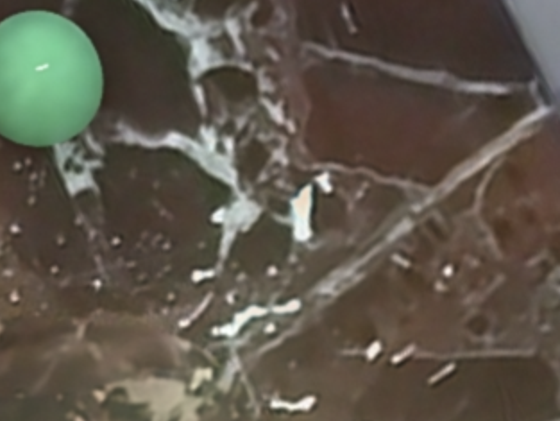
- Estimate depth: the green round dome cap seen at (58, 74). Answer in centimetres. Number only.
= 44.7
- How far does the spot at pixel (43, 300) lie from the point of view of this shot? Answer in centimetres. Number only.
= 48.4
- Work out how far the spot at pixel (237, 206) is from the camera's viewpoint. Answer in centimetres. Number only.
= 51.0
- Depth of the spot at pixel (505, 185) from the viewer? Answer in centimetres. Number only.
= 54.2
- Report the depth value at the spot at pixel (503, 249). Answer in centimetres. Number only.
= 53.7
- How far into the scene is the spot at pixel (43, 267), counting from the camera? Answer in centimetres. Number only.
= 48.6
- Give an estimate of the distance between the spot at pixel (237, 206) and the green round dome cap seen at (58, 74). Answer in centimetres. Number only.
= 11.3
- Can you measure the spot at pixel (43, 267) to the spot at pixel (149, 309)? Answer in centimetres. Number only.
= 5.3
